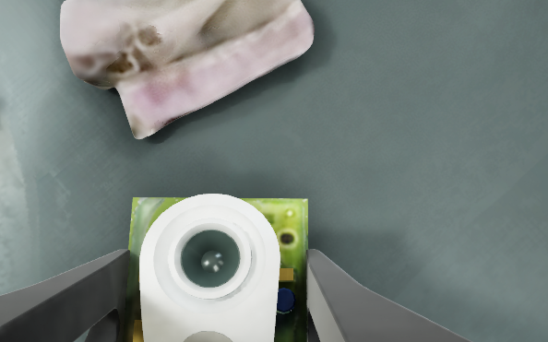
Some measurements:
How much distance separates the camera from the pale pink rag at (230, 33)?
Answer: 165 millimetres
The spot at pixel (301, 212) and the spot at pixel (310, 22): which is further from the camera?
Answer: the spot at pixel (310, 22)
Which has the larger distance to the camera, the spot at pixel (332, 280) or the spot at pixel (290, 206)?
Answer: the spot at pixel (290, 206)
How far away does the spot at pixel (89, 17) sit from the point where this was shot?
Answer: 151 millimetres
Let me know whether the spot at pixel (190, 11) is farther from the camera than 81 millimetres. True or false?
Answer: true
Along the viewing direction, how far away is the spot at pixel (159, 264)?
Answer: 108 millimetres
Can you measure the pale pink rag at (230, 33) to the spot at pixel (190, 11)?
Answer: 14 millimetres
How far would I have to move to get from the spot at pixel (332, 280) to the spot at pixel (310, 22) in a straight line?
Answer: 90 millimetres
